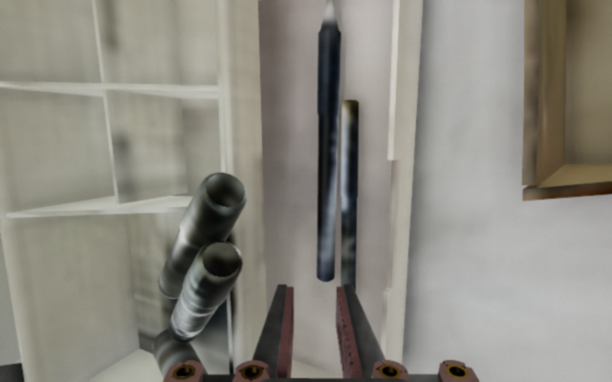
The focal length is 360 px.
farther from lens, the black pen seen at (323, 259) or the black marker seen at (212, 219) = The black pen
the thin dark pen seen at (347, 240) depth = 7 inches
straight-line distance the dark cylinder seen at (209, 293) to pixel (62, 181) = 4 inches
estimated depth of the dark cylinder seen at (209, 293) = 5 inches
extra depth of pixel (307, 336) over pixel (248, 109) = 2 inches
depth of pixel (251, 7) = 6 inches
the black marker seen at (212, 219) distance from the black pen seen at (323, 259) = 3 inches
